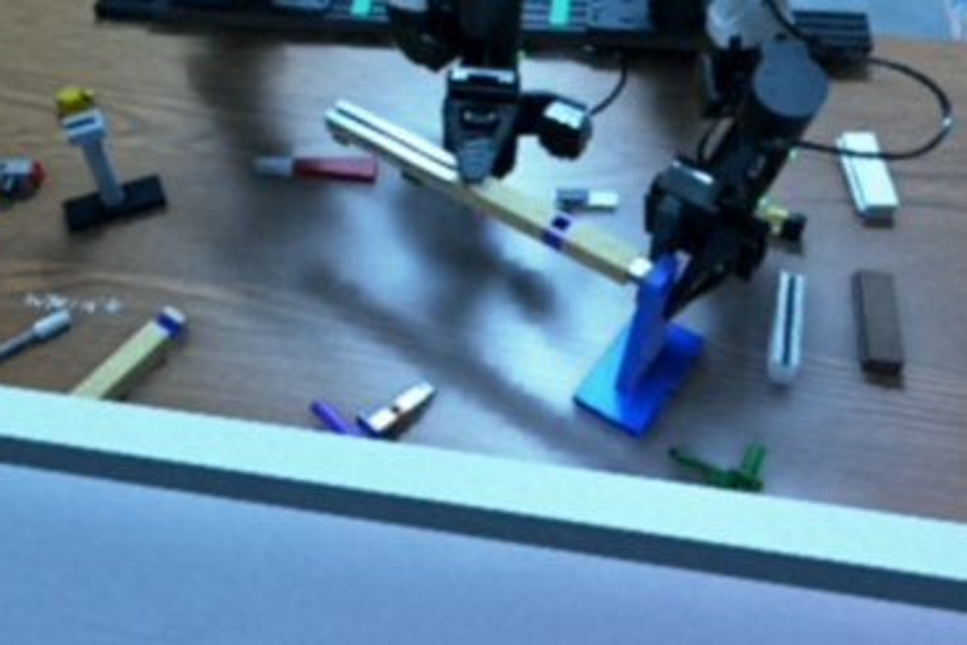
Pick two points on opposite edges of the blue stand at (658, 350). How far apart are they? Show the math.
Actual size: about 6.6 cm
Endpoints: (621, 328), (686, 368)
Size in the image = sqrt((686 - 621)^2 + (368 - 328)^2) = 76 px
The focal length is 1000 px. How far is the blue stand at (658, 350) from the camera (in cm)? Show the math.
Depth = focal length * actual size / size in the image = 1000 * 6.6 / 76 = 86.8 cm
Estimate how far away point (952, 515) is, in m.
0.786
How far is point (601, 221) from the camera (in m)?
0.997
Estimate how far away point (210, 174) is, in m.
1.059
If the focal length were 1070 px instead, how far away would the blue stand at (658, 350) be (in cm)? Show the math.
Depth = focal length * actual size / size in the image = 1070 * 6.6 / 76 = 92.9 cm
